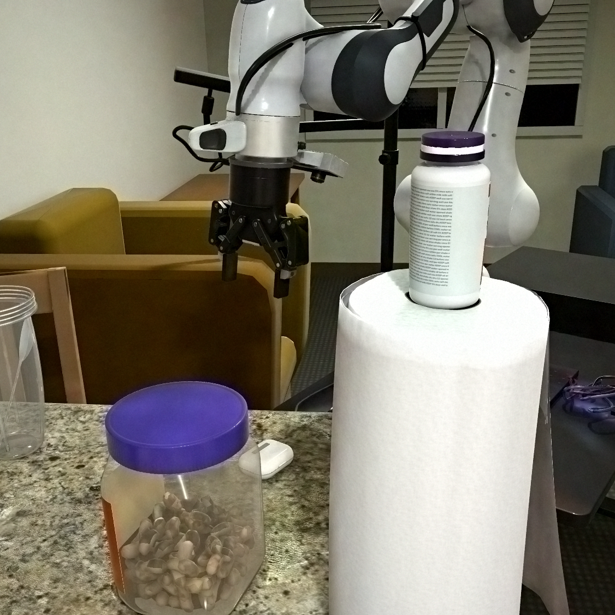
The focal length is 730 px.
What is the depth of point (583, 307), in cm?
171.5
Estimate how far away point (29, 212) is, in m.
2.07
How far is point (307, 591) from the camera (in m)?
0.63
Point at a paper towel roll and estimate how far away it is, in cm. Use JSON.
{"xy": [433, 533], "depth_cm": 47.9}
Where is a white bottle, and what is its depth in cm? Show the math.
Pixel: (450, 196)
Opposite edges: (445, 309), (452, 148)
Size in the image = sqrt((452 - 445)^2 + (309 - 148)^2) = 161 px
Physical size: about 9.9 cm
Distance from the camera = focal length * physical size / size in the image = 730 * 9.9 / 161 = 44.9 cm
